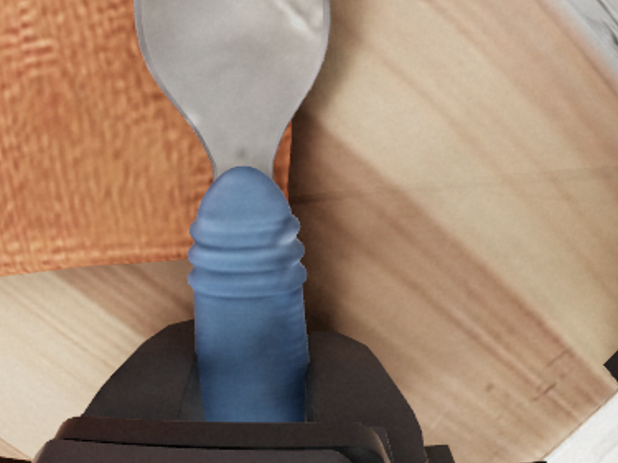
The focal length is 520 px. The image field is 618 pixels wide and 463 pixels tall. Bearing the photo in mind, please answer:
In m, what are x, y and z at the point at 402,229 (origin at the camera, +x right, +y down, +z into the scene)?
(0.019, 0.000, 0.102)

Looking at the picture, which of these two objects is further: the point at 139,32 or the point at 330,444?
the point at 139,32

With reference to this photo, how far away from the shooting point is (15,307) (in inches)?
4.16

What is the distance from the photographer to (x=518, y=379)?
11.6 centimetres

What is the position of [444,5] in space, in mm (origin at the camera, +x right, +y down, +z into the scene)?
(25, -41, 88)

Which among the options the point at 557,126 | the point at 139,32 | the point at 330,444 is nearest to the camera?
the point at 330,444

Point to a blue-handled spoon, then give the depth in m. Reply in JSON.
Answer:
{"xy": [239, 51], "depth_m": 0.081}

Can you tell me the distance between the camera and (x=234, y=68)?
0.081m

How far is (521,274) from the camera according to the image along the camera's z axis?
10.6 cm

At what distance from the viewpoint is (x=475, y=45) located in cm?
9.0

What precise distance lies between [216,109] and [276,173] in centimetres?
1.5

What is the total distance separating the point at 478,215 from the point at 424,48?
34 millimetres

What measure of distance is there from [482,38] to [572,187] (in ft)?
0.118

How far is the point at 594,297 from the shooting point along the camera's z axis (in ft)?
0.356

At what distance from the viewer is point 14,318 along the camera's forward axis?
10.7 centimetres

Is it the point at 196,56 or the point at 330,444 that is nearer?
the point at 330,444

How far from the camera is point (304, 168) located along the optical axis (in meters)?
0.097

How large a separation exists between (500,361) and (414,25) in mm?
76
